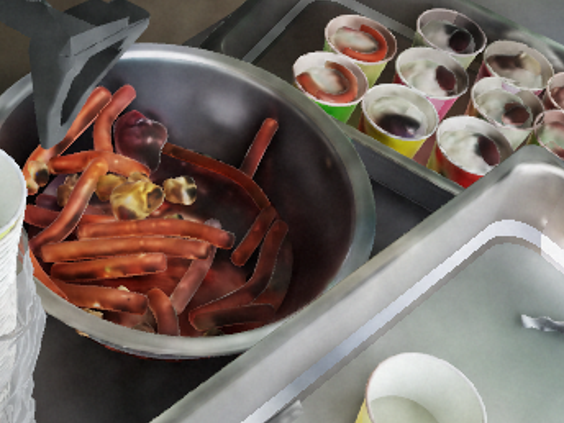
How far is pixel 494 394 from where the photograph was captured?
0.718 m

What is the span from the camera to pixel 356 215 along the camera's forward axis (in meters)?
0.807

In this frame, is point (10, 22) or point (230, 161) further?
point (230, 161)

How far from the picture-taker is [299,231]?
889 millimetres

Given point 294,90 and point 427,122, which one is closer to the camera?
point 294,90

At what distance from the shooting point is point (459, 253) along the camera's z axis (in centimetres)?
79.8

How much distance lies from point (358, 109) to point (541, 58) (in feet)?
0.794

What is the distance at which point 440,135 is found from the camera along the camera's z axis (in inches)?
39.72

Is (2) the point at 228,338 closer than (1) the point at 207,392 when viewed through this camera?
No

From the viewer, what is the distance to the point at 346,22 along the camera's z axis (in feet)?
3.568

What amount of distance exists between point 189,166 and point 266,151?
0.273 feet

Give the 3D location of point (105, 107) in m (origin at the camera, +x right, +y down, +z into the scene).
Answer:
(-0.178, -0.106, 0.870)

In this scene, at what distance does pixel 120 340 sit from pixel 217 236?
154 millimetres

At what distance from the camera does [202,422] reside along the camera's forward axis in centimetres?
58.3

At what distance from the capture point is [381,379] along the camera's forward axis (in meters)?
0.658

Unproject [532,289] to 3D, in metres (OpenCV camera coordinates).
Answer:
(0.221, 0.070, 0.800)

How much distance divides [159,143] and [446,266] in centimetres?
30.9
